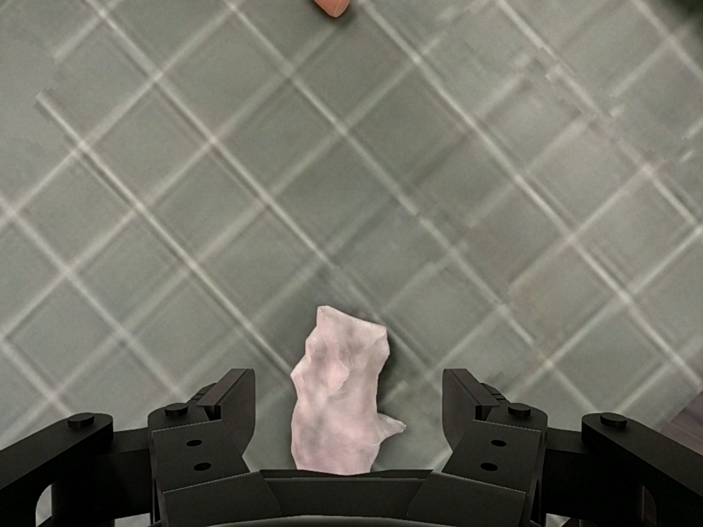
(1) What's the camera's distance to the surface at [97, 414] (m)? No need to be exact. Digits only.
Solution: 0.10
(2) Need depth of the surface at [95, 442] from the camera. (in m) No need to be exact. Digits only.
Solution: 0.09
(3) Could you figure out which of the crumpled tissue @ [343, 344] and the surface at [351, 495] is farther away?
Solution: crumpled tissue @ [343, 344]
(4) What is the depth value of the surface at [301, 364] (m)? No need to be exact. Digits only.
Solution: 0.19
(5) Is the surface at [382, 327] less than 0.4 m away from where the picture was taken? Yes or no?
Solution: Yes.
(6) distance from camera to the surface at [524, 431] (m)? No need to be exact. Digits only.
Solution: 0.08
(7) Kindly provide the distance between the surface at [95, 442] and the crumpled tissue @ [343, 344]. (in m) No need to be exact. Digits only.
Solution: 0.11
